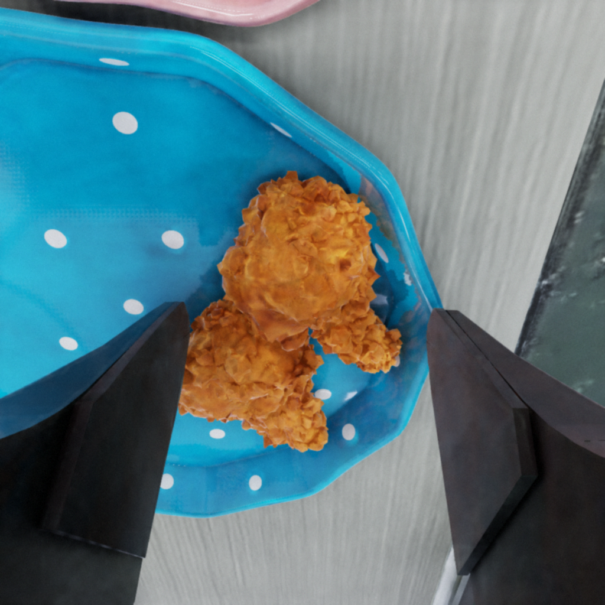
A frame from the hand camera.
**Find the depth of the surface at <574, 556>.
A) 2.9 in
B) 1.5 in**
A

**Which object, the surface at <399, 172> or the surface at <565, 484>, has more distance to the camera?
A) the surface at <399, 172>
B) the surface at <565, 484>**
A

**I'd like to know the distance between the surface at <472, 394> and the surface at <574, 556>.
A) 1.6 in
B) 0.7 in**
A

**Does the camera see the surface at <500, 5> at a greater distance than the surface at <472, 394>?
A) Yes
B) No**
A

